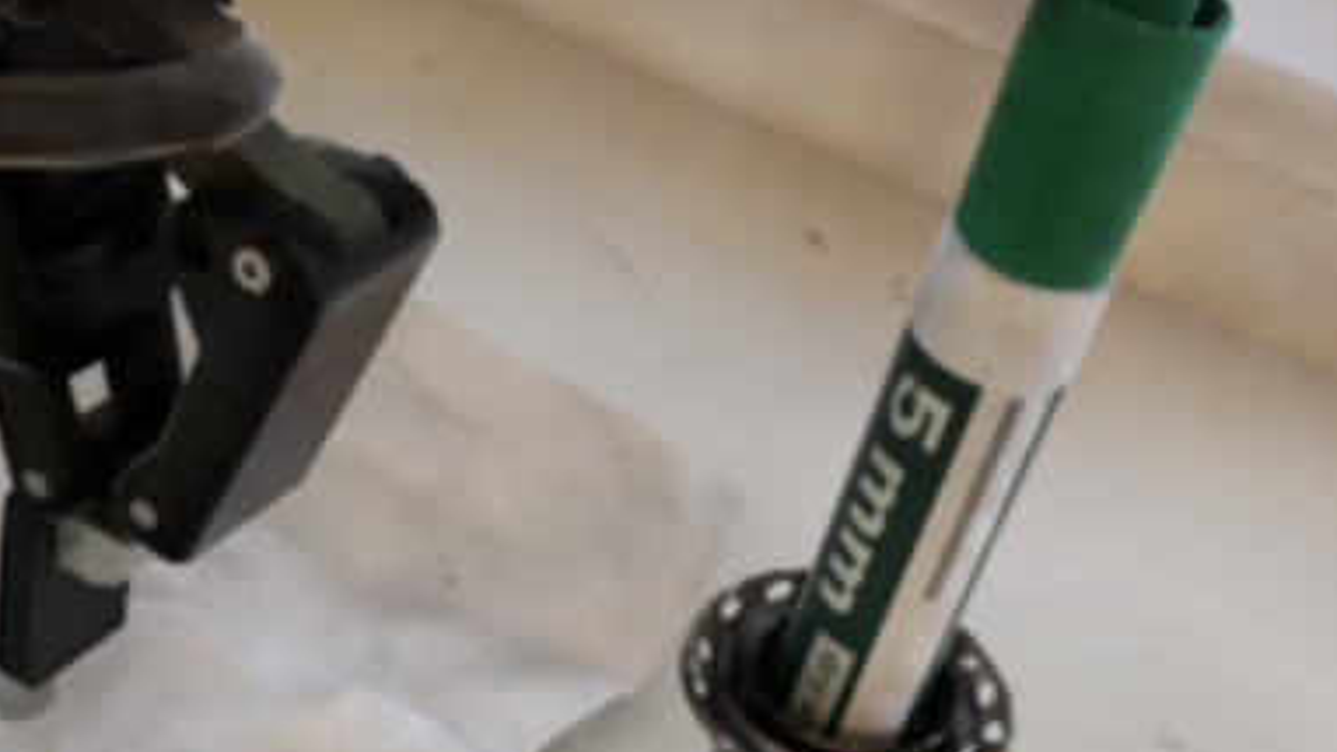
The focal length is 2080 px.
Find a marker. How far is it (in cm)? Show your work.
Location: (908, 463)
Edges: (854, 458), (1005, 521)
Size in the image = √((1005 - 854)² + (521 - 458)²) = 164 px
Real size ≈ 1.7 cm
Depth = focal length · real size / size in the image = 2080 · 1.7 / 164 = 21.6 cm
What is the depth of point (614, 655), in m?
0.35
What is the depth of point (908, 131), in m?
0.51
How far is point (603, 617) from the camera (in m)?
0.35
